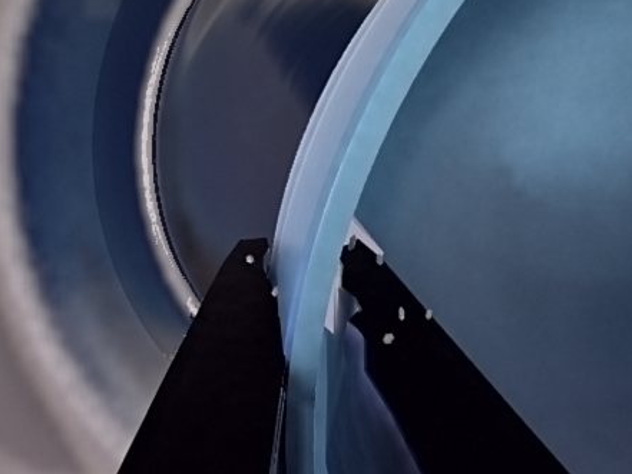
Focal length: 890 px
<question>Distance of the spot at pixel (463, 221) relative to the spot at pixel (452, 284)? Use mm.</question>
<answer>Around 9 mm</answer>
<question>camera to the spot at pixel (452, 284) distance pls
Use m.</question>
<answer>Around 0.131 m</answer>
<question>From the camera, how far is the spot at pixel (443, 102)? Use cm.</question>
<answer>Around 12.1 cm</answer>
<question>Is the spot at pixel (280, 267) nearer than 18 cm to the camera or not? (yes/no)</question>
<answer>Yes</answer>
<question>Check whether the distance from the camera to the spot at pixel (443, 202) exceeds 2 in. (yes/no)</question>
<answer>Yes</answer>
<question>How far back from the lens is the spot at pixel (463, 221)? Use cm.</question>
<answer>Around 12.9 cm</answer>
